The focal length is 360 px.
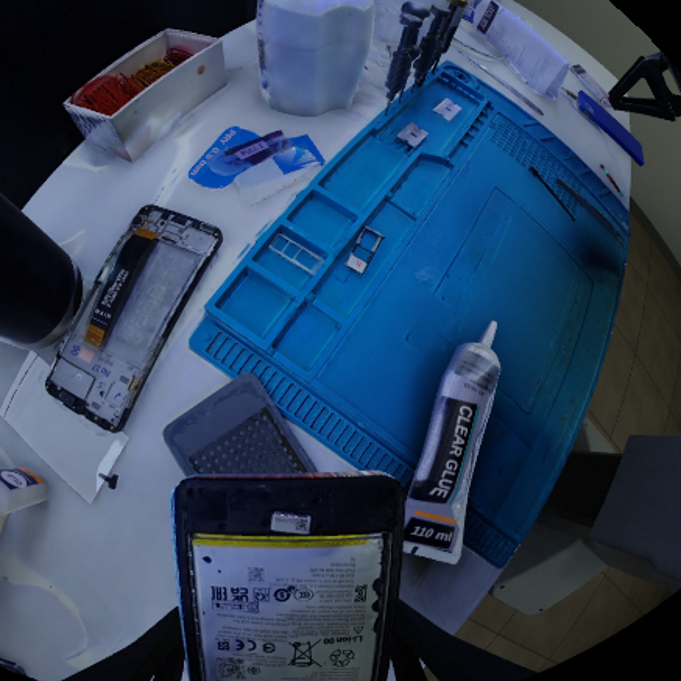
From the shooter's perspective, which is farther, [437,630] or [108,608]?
[108,608]

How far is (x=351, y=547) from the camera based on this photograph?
4.01 inches

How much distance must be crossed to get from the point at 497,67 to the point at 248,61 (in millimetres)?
337

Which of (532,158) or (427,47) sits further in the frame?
(532,158)

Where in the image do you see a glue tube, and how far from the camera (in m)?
(437, 513), 0.207 m

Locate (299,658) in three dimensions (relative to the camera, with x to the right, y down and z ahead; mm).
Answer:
(-9, 111, 89)

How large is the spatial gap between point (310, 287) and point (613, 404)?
1.53 meters

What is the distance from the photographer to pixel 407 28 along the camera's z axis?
19.9cm

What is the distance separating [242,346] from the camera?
0.740ft

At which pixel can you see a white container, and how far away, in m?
[290,22], 0.189 m

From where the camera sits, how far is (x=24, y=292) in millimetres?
148

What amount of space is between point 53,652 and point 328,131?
0.52 meters

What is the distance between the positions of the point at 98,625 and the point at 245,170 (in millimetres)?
381

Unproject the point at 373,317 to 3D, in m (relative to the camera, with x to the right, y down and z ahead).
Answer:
(0.023, -0.016, 0.248)

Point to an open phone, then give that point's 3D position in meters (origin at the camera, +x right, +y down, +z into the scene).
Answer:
(261, 566), at (-0.024, 0.072, 0.095)

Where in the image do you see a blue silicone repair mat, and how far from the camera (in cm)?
(284, 323), 22.4 cm

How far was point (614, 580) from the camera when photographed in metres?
1.05

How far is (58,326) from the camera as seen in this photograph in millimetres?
193

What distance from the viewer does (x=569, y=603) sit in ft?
3.22

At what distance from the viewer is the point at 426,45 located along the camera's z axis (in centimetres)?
24.4

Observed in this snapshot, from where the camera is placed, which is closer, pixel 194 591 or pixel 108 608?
pixel 194 591
